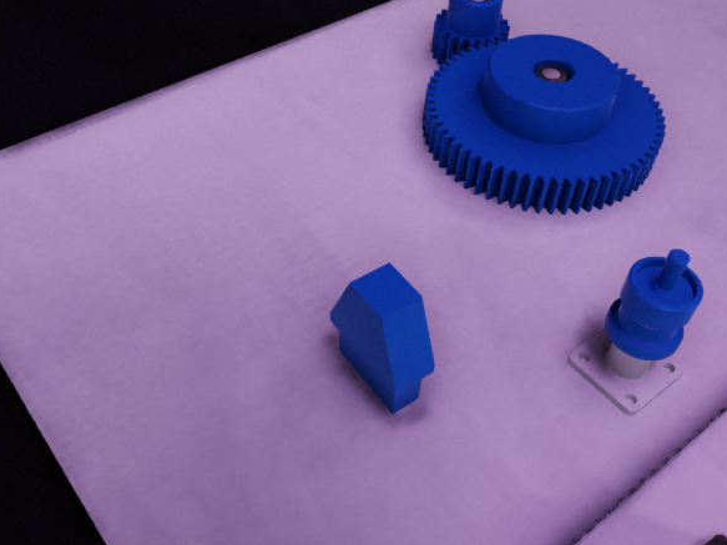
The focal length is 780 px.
Q: Give an estimate of the distance between the small blue gear at (455, 20) and the large blue round gear at (546, 151). Tell me briefly.
A: About 2.2 in apart.
Q: what depth is the small blue gear at (455, 20) at
Tell me briefly.
A: 8.7 in from the camera.
Q: Is the spot at (21, 337) nearer the camera than the spot at (95, 195) is? Return a boolean.
A: True
Q: So how much further back is the large blue round gear at (546, 151) than the spot at (590, 348), then? Tell me briefly.
A: Roughly 1.1 in.
Q: how far away is the spot at (627, 216) from the camera in this shot
Answer in a sentence.
A: I'd say 7.5 in.
Q: How far is the spot at (574, 353) from where the picture was taken? Tell me briefly.
A: Looks like 6.3 in.
Q: Along the viewing direction, how far away is the spot at (117, 400)? Tell me briefly.
A: 6.0 in, roughly.
Q: Distance from camera to the spot at (227, 516): does it exceed 3 in? Return a boolean.
A: True
